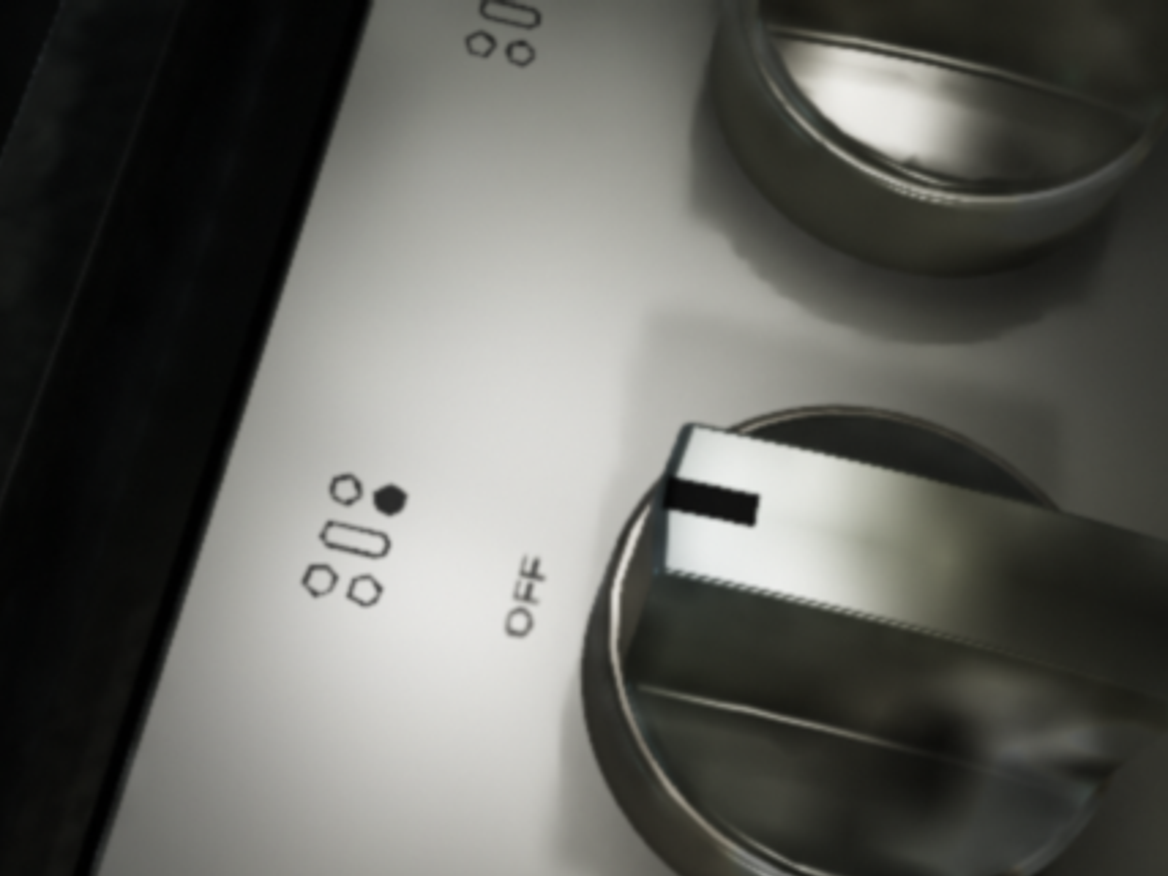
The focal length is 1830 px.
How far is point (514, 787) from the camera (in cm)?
18.3
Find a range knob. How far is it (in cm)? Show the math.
Pixel: (850, 730)
Edge pixels: (611, 556), (1102, 798)
Apparent size = sqrt((1102 - 611)^2 + (798 - 556)^2) = 547 px
Real size ≈ 5.0 cm
Distance = focal length * real size / apparent size = 1830 * 5.0 / 547 = 16.7 cm
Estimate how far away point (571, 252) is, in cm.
20.7
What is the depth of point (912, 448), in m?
0.179
